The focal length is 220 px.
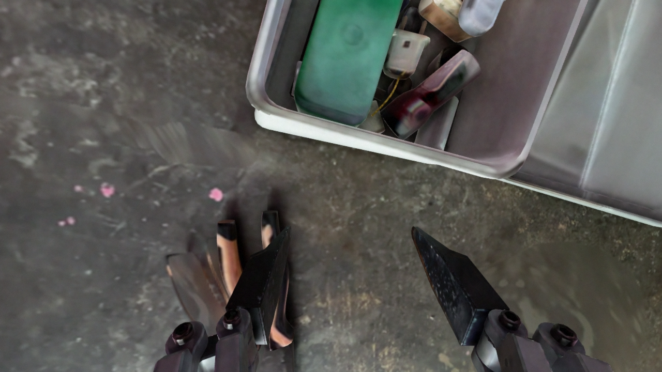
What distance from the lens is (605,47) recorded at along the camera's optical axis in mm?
222

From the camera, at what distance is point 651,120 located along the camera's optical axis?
0.227 m

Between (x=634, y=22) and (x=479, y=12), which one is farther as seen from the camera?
(x=634, y=22)

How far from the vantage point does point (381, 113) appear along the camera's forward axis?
7.95 inches

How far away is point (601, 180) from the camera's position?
232mm

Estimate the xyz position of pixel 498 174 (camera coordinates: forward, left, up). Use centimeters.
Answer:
(14.2, -10.7, 0.7)

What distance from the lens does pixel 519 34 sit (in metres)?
0.172

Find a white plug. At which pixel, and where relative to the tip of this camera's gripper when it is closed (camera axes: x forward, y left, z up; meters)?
[394, 63], offset (0.055, -0.043, 0.131)

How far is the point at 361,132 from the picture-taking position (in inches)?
5.51

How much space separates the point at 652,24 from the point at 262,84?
1.265 feet

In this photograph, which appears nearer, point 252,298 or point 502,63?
point 252,298

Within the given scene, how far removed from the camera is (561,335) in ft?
0.207

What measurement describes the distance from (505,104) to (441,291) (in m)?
0.152

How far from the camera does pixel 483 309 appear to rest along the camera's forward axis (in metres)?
0.075

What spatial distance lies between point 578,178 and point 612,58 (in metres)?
0.124

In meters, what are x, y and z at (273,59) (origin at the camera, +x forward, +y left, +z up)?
(0.221, 0.058, 0.127)

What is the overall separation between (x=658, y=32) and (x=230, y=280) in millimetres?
495

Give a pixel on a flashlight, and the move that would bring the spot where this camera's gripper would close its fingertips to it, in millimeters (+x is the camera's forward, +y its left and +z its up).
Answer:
(402,110), offset (52, -49, 89)
